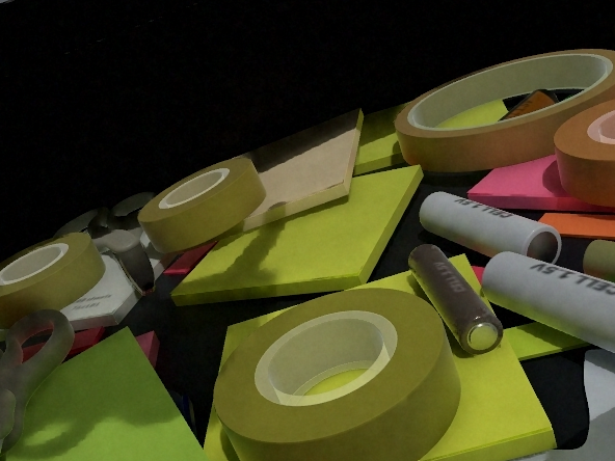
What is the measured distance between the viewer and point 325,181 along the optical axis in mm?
257

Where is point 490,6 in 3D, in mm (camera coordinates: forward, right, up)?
(369, 101, 123)

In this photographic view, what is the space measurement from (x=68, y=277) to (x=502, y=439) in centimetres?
19.0

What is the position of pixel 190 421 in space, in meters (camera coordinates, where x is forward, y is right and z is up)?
(0.162, -0.029, -0.047)

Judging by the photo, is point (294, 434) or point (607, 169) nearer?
point (294, 434)

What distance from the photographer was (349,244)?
0.220 m

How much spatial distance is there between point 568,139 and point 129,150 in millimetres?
232

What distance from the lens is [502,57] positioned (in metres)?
0.380

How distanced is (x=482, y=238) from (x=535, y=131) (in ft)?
0.203

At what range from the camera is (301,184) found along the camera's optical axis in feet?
0.877

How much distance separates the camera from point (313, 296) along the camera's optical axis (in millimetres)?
215

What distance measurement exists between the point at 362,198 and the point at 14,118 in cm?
19.8

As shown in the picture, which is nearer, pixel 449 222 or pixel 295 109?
pixel 449 222

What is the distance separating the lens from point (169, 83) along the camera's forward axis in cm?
34.8

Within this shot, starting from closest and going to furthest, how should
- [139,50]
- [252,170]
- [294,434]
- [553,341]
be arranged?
1. [294,434]
2. [553,341]
3. [252,170]
4. [139,50]

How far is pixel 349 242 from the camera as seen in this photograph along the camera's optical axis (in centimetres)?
22.1

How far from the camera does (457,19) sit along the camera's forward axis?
0.368m
